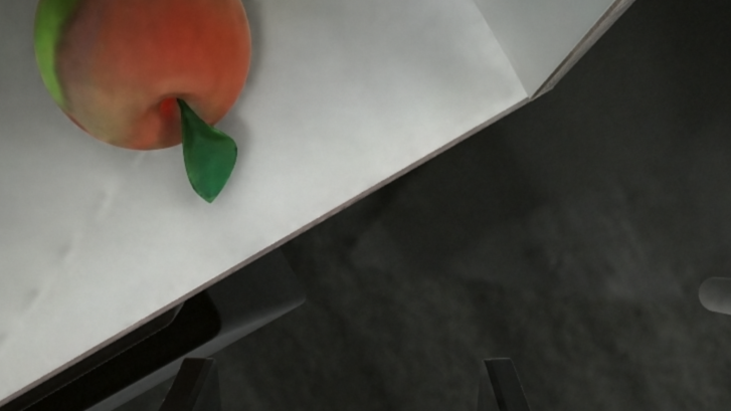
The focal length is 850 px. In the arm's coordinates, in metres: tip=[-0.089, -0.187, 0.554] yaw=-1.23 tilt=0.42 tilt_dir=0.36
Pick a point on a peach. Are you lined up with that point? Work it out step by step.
Peach: at (169, 18)
Going straight down, the gripper lands at: (374, 292)
Gap right in the image ≈ -0.062 m
Gap up in the image ≈ 0.108 m
Image right, in the arm's axes = (cos(yaw), sin(yaw)) = (cos(-1.23), sin(-1.23)) = (0.334, -0.942)
Image up, in the arm's axes = (-sin(yaw), cos(yaw)) = (0.942, 0.334)
Move = gap right * image right + gap up * image up = -0.062 * (0.334, -0.942) + 0.108 * (0.942, 0.334) = (0.081, 0.094) m
Goal = tip + move = (-0.089, -0.187) + (0.081, 0.094) = (-0.008, -0.093) m
Length of the move = sqrt(0.081^2 + 0.094^2) = 0.124 m
Lined up (within 0.02 m)? 0.124 >= 0.02, so no
